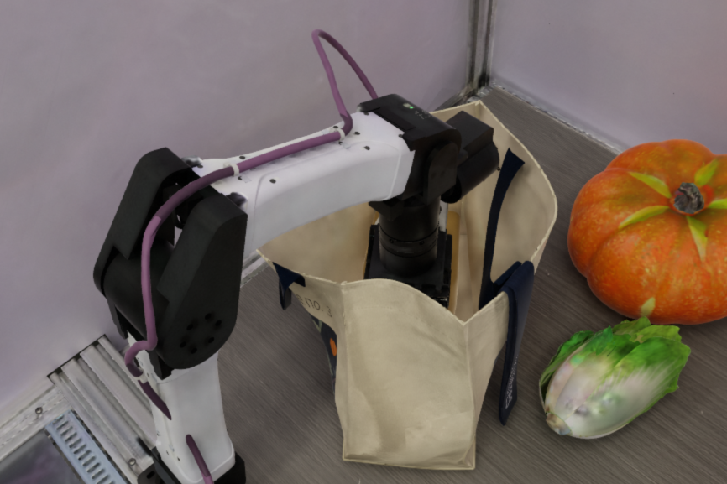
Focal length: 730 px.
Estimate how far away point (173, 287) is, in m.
0.479
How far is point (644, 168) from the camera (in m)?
0.857
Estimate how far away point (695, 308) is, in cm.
81.3
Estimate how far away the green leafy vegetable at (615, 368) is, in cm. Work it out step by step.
Physical span: about 17.4 cm
Opposite edges: (546, 415), (678, 327)
Span in the image = sqrt((678 - 546)^2 + (415 - 327)^2) = 159 px
Depth = focal length * physical span / span in the image = 730 * 17.4 / 159 = 79.9 cm
